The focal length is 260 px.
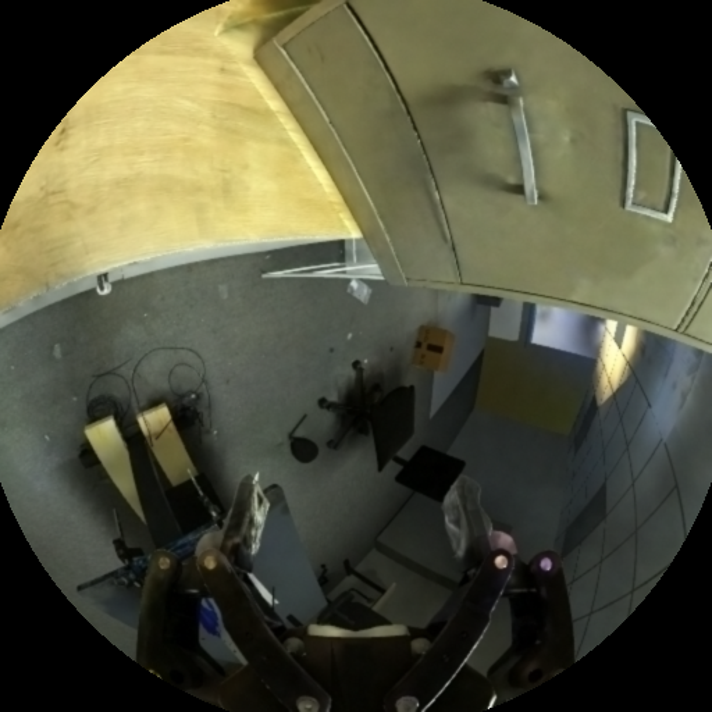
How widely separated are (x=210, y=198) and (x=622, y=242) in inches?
14.77

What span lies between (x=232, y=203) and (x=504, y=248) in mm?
275

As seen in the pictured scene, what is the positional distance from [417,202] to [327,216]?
10.7 centimetres

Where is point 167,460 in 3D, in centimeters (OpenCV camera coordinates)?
(-78.3, 43.6, 82.0)

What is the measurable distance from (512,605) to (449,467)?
1.79m

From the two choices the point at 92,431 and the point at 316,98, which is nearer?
the point at 316,98

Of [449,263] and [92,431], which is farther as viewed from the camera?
[92,431]

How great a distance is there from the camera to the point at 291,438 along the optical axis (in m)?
1.50

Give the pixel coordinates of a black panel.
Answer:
(433, 472)

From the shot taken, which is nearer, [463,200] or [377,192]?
[463,200]

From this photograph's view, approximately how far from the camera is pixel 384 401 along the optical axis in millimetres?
1434

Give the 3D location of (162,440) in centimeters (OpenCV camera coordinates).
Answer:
(-77.3, 33.5, 79.7)

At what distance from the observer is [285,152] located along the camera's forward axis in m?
0.21

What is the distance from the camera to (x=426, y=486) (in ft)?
4.90

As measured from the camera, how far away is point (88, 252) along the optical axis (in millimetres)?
106

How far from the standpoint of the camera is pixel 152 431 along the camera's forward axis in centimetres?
76.1

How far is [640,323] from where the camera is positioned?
6.66 inches

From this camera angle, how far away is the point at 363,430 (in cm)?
202.9
